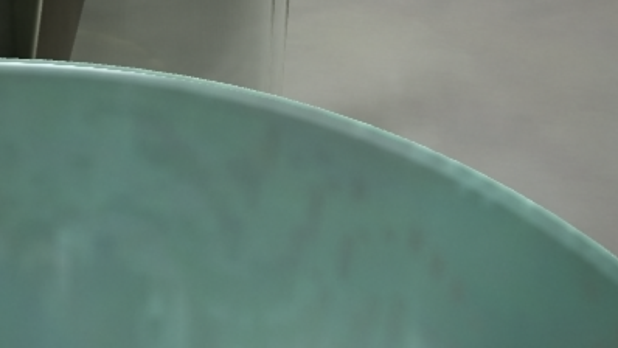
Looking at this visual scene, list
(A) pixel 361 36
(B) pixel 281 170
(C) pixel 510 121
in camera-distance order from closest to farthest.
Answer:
1. (B) pixel 281 170
2. (C) pixel 510 121
3. (A) pixel 361 36

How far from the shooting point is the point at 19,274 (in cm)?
15.4

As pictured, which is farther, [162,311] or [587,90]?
[587,90]

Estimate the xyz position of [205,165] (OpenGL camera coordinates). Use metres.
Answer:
(-0.014, 0.001, -0.146)

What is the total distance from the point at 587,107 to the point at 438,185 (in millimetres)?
193

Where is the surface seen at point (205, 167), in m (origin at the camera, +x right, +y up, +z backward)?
(-0.014, 0.001, -0.146)

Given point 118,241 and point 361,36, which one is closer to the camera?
point 118,241

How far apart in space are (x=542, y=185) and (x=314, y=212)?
14.4 cm

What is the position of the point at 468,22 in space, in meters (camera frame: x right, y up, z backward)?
(0.051, 0.048, -0.358)

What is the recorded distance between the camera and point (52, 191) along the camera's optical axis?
0.151m

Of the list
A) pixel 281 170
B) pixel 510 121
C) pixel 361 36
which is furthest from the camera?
pixel 361 36

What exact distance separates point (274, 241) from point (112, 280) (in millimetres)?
25

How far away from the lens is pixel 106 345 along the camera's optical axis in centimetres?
15.5

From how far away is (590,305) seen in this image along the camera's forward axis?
117 mm

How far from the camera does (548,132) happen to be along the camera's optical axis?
0.978 feet

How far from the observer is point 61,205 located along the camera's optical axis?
151 millimetres

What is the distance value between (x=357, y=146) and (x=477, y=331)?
0.085 ft

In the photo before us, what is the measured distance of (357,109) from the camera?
301 mm

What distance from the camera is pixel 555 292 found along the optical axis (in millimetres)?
121

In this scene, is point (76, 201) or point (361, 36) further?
point (361, 36)

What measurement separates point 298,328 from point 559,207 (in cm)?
13.4

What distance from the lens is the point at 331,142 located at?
0.452 feet
